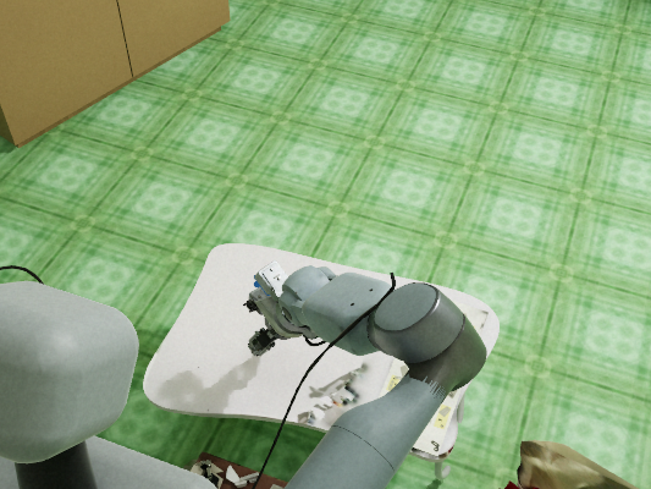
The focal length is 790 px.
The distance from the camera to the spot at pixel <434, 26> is 2.9 m.
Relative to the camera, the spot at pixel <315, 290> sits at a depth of 1.2 m.
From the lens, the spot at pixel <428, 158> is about 2.4 m away.
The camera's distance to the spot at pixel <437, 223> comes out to 2.2 m.
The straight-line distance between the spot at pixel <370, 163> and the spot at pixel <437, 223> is 0.3 m.
